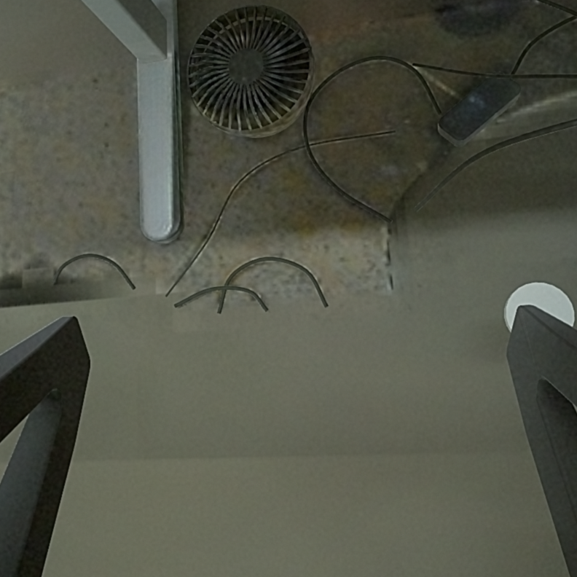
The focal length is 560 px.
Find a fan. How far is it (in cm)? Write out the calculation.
Location: (269, 55)
Opposite edges: (250, 5), (250, 137)
Size in the image = 137 - 5 = 132 px
Actual size ≈ 21.4 cm
Distance = focal length · actual size / size in the image = 560 · 21.4 / 132 = 90.8 cm
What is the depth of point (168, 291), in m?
0.917
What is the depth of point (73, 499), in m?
0.888
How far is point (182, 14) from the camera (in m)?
1.025
